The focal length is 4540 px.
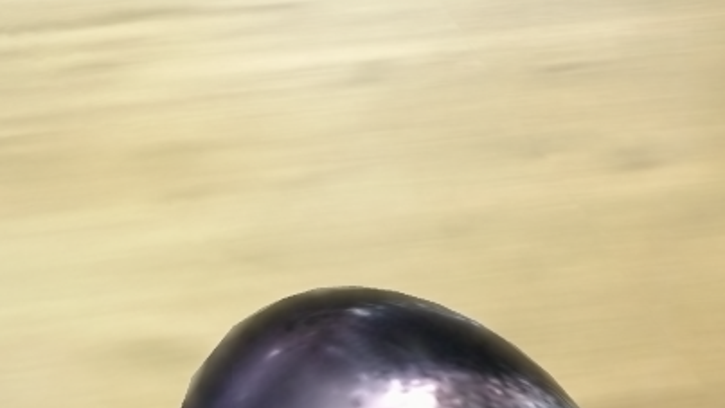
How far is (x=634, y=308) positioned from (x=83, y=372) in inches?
4.01

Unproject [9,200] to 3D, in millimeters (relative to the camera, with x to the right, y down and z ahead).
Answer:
(-63, -1, 813)

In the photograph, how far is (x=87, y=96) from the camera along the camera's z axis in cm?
84.7

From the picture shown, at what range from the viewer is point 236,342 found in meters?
0.61

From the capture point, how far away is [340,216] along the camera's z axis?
0.82 m

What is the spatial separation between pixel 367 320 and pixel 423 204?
227mm

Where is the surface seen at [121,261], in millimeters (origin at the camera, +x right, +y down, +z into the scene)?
(-42, 10, 799)

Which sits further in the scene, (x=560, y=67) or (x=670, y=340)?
(x=560, y=67)

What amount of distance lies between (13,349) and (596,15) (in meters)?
0.17

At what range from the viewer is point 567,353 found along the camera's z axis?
0.79 metres

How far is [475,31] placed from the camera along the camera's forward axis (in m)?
0.88

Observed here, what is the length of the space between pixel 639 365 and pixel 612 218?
0.158ft

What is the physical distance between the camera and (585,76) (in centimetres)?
87.2

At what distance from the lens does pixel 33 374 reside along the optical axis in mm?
766

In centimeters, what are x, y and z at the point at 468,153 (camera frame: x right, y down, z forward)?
(2.0, -0.9, 84.3)

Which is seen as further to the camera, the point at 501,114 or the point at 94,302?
the point at 501,114

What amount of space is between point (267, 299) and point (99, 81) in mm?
78

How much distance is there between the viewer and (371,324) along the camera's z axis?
1.963 feet

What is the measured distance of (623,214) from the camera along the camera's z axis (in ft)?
2.72

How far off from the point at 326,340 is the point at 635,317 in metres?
0.21

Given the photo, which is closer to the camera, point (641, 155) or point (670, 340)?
point (670, 340)
